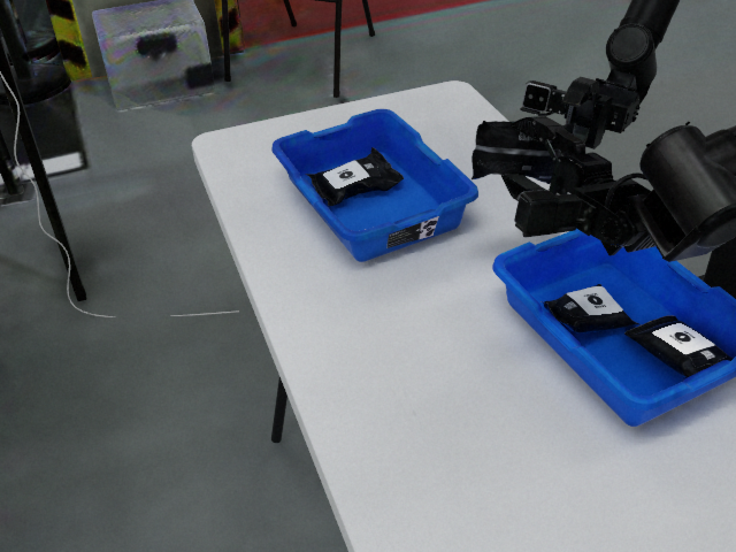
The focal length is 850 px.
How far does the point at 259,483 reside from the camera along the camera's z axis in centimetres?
192.6

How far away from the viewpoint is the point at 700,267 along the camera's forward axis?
2444 millimetres

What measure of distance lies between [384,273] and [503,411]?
1.043 feet

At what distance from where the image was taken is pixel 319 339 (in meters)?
1.20

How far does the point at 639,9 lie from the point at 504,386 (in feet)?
2.27

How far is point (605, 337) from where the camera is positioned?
1.18 metres

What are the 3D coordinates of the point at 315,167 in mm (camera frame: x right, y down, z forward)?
(-94, -195, 1516)

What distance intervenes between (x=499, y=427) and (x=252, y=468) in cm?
102.2

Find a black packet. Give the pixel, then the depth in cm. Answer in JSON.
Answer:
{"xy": [696, 349], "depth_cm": 111.3}

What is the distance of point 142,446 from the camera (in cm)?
201.8

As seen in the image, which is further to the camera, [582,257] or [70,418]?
[70,418]

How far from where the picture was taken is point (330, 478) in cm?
101.9

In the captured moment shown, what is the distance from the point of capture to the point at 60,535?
1.84 meters

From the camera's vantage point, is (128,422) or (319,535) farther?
(128,422)

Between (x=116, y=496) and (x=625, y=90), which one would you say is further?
(x=116, y=496)

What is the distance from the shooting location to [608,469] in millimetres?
1014

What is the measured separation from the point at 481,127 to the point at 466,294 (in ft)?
0.86

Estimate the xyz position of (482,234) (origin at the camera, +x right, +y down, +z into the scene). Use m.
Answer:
(0.186, -0.068, 1.372)
